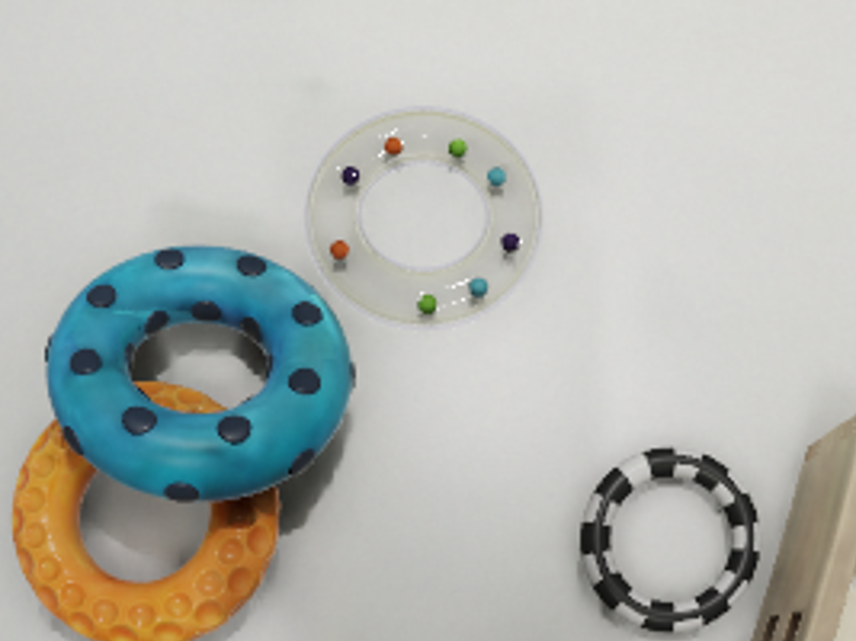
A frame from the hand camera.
Compared to 0.034 m, is the clear ring seen at (418, 142) wider?
Answer:
yes
width check, the blue ring seen at (309, 405) vs 0.15 m: is it wider
Answer:
no
Tell me which of the clear ring seen at (418, 142) and the blue ring seen at (309, 405) sits nearer to the lens.
Answer:
The blue ring is closest.
What's the camera's distance to the orange ring seen at (56, 552)?
Answer:
Close to 0.312 m.
